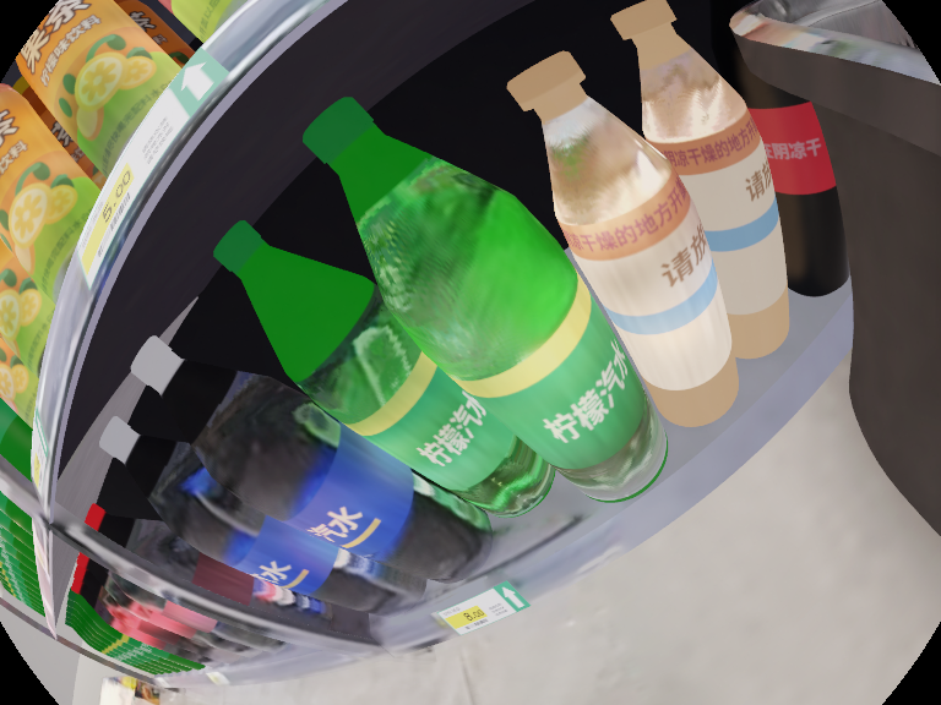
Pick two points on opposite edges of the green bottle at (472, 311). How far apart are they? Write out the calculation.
True size ≈ 8.5 cm
Opposite edges: (427, 357), (551, 233)
Size in pixels = √((551 − 427)² + (357 − 233)²) = 175 px
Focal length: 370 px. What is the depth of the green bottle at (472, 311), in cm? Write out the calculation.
Distance from the camera = focal length × true size / size in pixels = 370 × 8.5 / 175 = 18.0 cm
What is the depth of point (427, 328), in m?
0.17
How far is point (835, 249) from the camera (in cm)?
20.6
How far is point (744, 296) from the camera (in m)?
0.23
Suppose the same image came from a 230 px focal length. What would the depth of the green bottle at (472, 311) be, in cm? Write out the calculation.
Distance from the camera = focal length × true size / size in pixels = 230 × 8.5 / 175 = 11.2 cm
